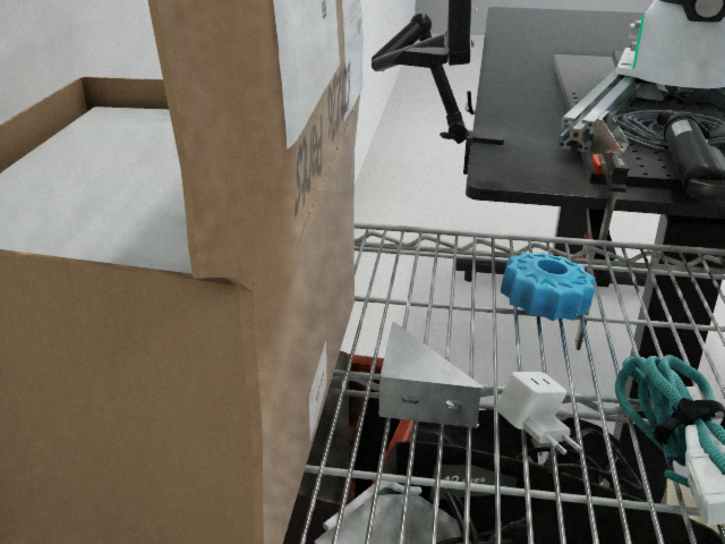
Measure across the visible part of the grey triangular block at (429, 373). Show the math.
Physical span ≈ 6.8 cm
Edges: (382, 368), (474, 379)
Span in the image = √((474 - 382)² + (379 - 368)²) = 93 px
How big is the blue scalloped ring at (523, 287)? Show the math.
Physical span ≈ 8.2 cm
Edges: (503, 275), (592, 297)
Span in the image = √((592 - 503)² + (297 - 275)²) = 92 px
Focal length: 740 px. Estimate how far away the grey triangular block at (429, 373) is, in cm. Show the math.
Depth = focal length × physical span / span in the image = 740 × 6.8 / 93 = 54.1 cm
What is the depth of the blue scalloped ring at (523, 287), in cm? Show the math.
Depth = focal length × physical span / span in the image = 740 × 8.2 / 92 = 66.0 cm
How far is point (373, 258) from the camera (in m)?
2.249
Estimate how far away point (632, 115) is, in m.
1.010
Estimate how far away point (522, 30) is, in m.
1.636
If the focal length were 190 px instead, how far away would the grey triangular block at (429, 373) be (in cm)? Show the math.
Depth = focal length × physical span / span in the image = 190 × 6.8 / 93 = 13.9 cm
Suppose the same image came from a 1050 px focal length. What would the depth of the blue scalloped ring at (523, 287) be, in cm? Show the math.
Depth = focal length × physical span / span in the image = 1050 × 8.2 / 92 = 93.6 cm
